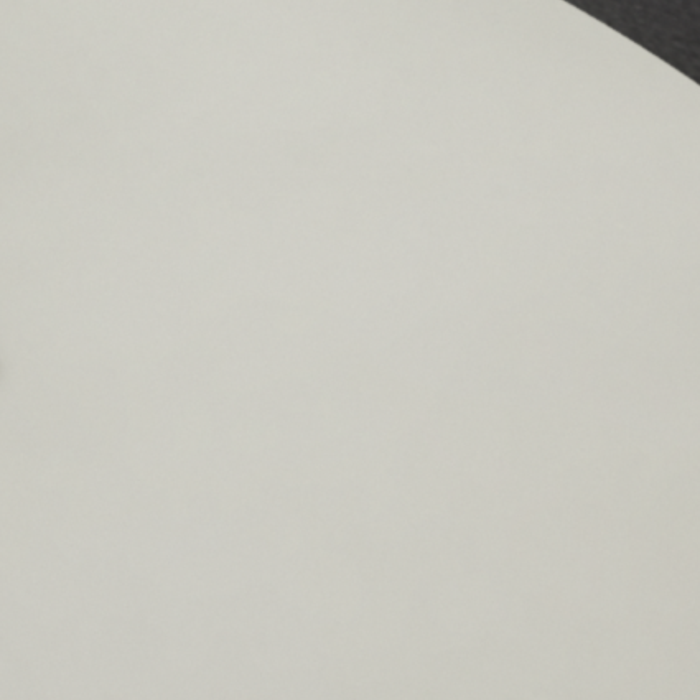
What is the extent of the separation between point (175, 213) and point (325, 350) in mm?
94

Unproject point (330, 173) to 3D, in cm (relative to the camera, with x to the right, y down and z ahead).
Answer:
(-0.9, -7.7, 62.2)

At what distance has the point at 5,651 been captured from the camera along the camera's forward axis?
1.441 ft

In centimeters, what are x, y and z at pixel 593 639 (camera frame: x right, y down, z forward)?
(7.7, 9.3, 48.0)

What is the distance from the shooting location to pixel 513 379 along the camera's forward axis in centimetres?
55.4

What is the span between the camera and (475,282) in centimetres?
58.8

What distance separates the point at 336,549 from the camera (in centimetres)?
48.7

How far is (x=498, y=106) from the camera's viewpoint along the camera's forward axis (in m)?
0.673

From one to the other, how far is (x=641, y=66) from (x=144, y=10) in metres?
0.245

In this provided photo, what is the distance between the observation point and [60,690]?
0.434m

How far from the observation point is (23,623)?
17.60 inches

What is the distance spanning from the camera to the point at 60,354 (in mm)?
526

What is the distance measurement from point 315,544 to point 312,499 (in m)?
0.018

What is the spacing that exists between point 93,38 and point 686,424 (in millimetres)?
323

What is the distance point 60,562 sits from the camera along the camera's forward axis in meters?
0.465

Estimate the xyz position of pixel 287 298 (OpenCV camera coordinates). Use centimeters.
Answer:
(-2.5, -2.0, 56.5)
